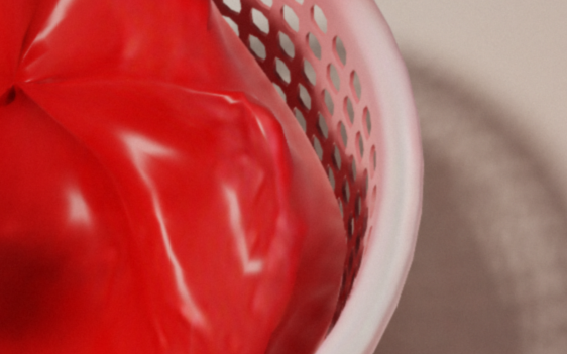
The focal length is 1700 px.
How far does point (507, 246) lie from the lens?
88.3 cm

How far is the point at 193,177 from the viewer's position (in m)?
0.585

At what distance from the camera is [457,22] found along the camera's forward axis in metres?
0.955

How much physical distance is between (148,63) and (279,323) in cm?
10.0

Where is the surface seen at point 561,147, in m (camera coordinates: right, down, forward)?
(0.149, -0.016, 0.913)

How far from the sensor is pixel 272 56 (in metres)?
0.706

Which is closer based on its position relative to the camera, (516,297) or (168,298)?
(168,298)

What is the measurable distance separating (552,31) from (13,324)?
17.78 inches

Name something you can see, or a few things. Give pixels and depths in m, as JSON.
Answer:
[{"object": "pink basket", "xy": [398, 159], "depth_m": 0.600}]

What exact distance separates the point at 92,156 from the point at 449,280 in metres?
0.308

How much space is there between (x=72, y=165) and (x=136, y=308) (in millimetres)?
62

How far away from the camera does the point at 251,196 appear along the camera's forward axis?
0.582 meters

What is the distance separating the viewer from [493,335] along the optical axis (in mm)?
857

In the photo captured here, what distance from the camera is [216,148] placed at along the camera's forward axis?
58.4 centimetres

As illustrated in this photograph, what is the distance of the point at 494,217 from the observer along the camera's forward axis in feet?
2.925

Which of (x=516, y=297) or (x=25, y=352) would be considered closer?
(x=25, y=352)

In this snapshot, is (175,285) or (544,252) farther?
(544,252)

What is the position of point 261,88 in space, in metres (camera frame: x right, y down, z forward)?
(-0.008, -0.032, 0.607)
